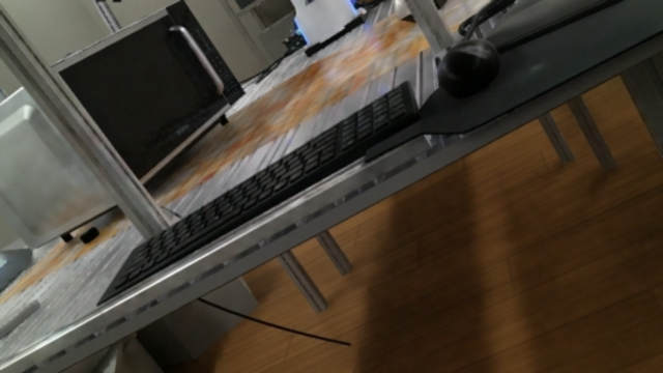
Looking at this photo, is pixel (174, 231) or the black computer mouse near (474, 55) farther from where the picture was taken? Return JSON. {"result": "pixel (174, 231)"}
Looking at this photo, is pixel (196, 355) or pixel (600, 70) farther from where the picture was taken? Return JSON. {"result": "pixel (196, 355)"}
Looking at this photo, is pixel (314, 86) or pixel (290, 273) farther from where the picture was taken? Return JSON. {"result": "pixel (290, 273)"}
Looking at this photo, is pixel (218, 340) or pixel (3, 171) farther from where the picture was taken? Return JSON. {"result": "pixel (218, 340)"}
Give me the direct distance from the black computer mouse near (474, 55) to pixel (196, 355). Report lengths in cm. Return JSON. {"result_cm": 214}
